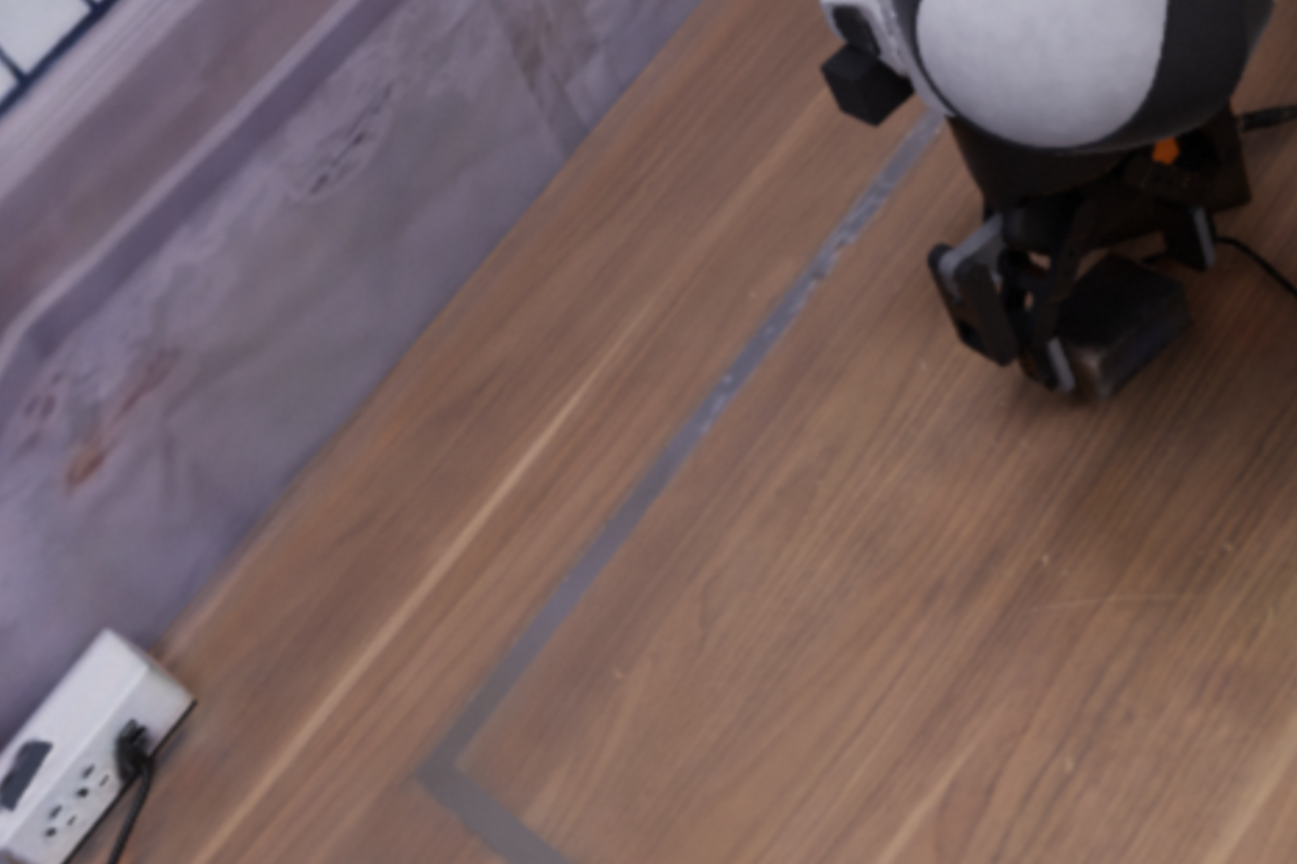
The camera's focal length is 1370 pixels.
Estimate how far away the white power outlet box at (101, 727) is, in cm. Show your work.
True size ≈ 14.2 cm
Edges: (0, 849), (157, 661)
Apparent size = √((157 - 0)² + (849 - 661)²) = 245 px
Distance = focal length · true size / apparent size = 1370 · 14.2 / 245 = 79.4 cm
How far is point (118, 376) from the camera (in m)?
0.850
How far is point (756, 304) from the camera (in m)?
0.809
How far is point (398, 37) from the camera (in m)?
0.868
